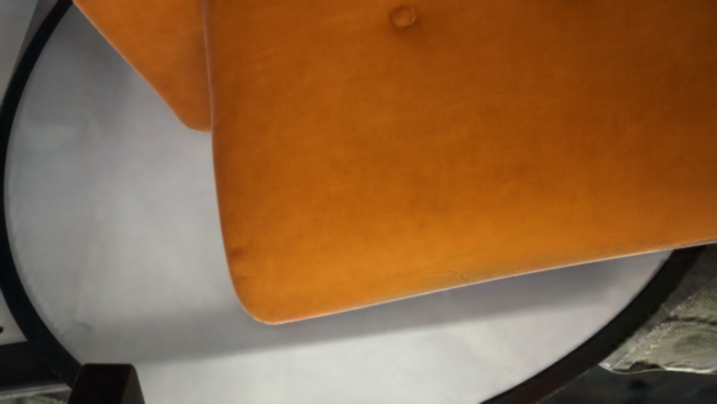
Please compute the straight-line distance between the spot at (202, 183) and the spot at (611, 337). Give it in cm. Roughly 56.8 cm in a straight line.
Tell me how far into the scene the spot at (3, 155) sits, measured from the camera. Give it in cm. That's 115.3 cm.
how far away is the spot at (540, 243) from the camera in this shot
Give it in cm. 78.2 cm from the camera.
For the spot at (611, 337) and the spot at (202, 183), whose distance to the camera is larger? Farther: the spot at (202, 183)
